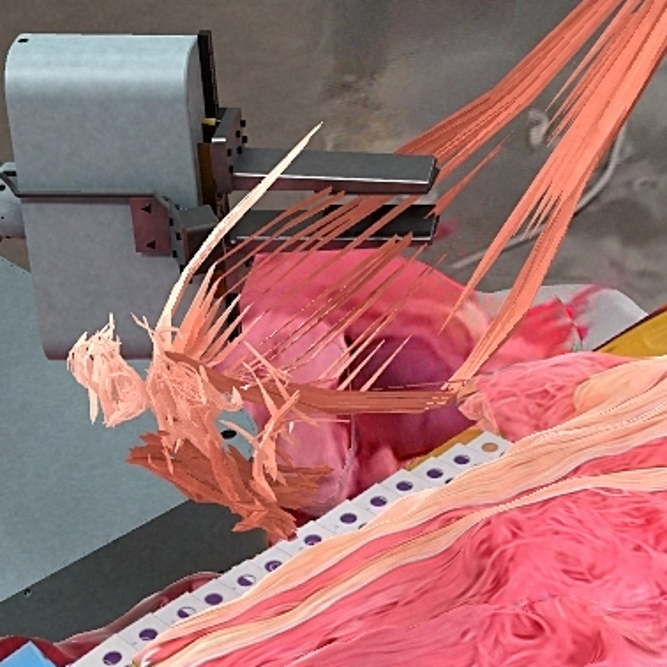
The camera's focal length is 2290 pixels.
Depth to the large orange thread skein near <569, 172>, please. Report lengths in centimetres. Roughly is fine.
about 105 cm
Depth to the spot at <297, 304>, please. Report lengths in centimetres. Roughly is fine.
about 224 cm
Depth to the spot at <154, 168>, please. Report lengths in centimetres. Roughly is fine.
about 102 cm
